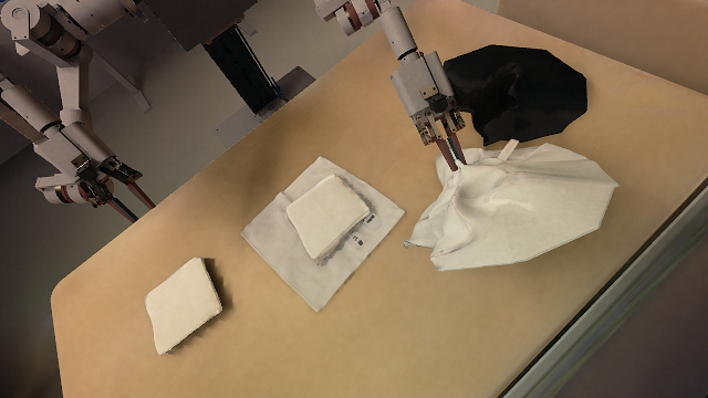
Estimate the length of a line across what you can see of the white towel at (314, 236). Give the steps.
True size ≈ 30.4 cm
Opposite edges: (277, 274), (368, 183)
Apparent size = √((368 - 277)² + (274 - 183)²) = 129 px
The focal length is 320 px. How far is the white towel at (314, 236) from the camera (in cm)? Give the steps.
Distance from the camera = focal length · true size / apparent size = 320 · 30.4 / 129 = 75.4 cm
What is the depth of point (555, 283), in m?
0.581
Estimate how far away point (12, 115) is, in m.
0.591
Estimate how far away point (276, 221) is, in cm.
80.6
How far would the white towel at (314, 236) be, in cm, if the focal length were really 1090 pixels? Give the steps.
Distance from the camera = focal length · true size / apparent size = 1090 · 30.4 / 129 = 256.9 cm
